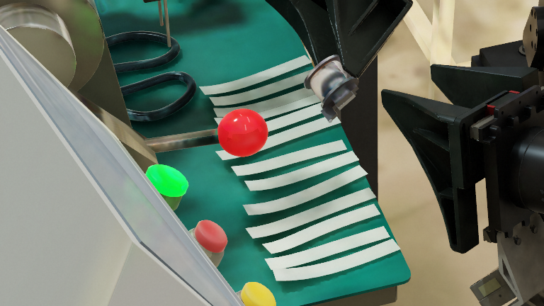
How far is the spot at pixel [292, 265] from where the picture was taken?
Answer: 98.3cm
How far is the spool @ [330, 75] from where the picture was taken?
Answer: 98.1cm
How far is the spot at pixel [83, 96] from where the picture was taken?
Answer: 77.8cm
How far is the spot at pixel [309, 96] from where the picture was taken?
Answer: 113.0cm
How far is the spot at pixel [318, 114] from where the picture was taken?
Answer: 111.2cm
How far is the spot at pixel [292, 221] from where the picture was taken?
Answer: 102.1cm
